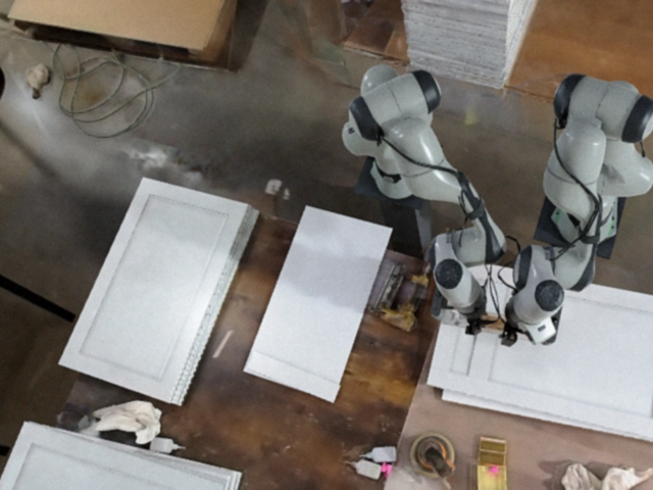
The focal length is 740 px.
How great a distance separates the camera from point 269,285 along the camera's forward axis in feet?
7.663

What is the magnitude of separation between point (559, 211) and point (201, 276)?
1.109 metres

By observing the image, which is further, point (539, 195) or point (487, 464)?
point (539, 195)

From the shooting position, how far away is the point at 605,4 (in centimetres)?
303.9

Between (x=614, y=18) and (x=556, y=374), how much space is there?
5.543 feet

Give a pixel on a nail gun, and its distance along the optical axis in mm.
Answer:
(383, 307), 2205 mm

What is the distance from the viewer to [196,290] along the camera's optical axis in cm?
229.6

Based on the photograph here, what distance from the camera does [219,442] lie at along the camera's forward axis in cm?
218.8

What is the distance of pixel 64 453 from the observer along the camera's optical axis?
217.1cm

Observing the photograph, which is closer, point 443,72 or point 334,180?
point 443,72

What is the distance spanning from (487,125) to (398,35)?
0.572 m

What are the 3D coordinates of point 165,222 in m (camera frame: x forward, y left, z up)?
(2.403, 0.519, 0.074)

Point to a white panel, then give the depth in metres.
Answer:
(321,244), 2.336 metres

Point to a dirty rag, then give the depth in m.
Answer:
(616,478), 1.915 m

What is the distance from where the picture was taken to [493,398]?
2.052 meters

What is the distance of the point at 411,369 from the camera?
7.079 feet

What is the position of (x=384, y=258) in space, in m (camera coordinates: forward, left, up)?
(2.288, -0.178, -0.043)

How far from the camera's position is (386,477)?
206.4cm

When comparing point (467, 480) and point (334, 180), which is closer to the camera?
point (467, 480)

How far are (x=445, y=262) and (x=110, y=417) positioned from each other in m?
1.115
